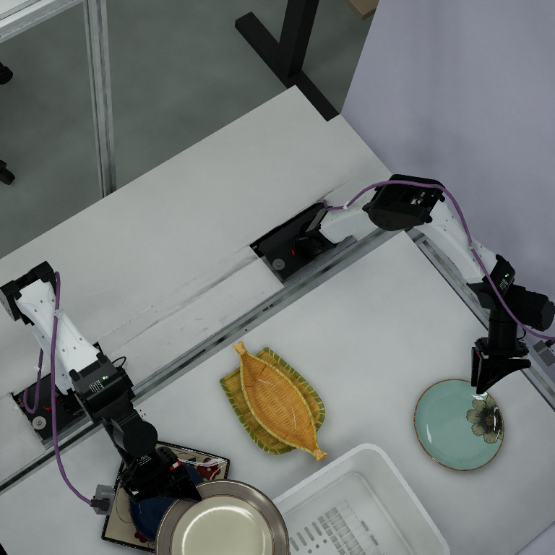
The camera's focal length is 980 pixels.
Prompt: Estimate the true distance between the round mint green plate seen at [462, 446] and the point at [51, 340]. [m] No need to be exact.
Response: 0.9 m

Prompt: How far does the round mint green plate seen at [462, 446] lie from the point of view of this shot (m)? No need to be exact.
Response: 2.1 m

Prompt: How far off is the orange leaf shaped dish seen at [275, 401] from whoever took this picture (m)? No need to be exact.
Response: 2.0 m

Prompt: Depth reading at the point at [51, 340] (m)? No need to be exact.
Response: 1.6 m

Prompt: which one closer to camera, the point at [18, 260] or the point at [27, 60]?
Response: The point at [18, 260]

